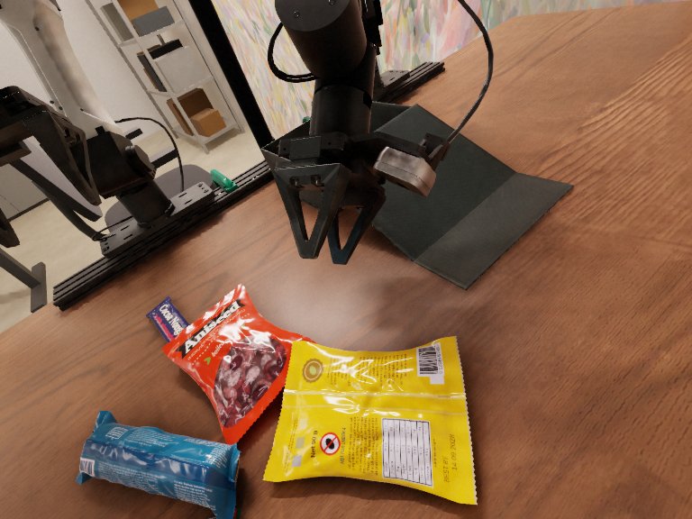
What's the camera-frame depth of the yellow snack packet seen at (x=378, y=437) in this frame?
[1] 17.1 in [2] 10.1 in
2
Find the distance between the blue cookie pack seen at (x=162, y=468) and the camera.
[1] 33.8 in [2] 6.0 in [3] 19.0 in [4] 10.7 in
4
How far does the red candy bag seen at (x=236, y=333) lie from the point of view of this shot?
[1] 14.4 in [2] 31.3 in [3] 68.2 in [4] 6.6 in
1
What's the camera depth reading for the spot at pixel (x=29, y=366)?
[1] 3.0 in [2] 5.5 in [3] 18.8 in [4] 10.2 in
3
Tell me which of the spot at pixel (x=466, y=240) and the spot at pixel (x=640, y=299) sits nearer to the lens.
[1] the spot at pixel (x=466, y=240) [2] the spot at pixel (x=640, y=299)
2
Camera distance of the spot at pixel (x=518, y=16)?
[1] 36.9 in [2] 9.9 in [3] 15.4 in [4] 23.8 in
1
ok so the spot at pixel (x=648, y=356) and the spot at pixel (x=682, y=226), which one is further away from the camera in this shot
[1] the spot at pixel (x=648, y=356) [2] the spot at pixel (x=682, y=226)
2
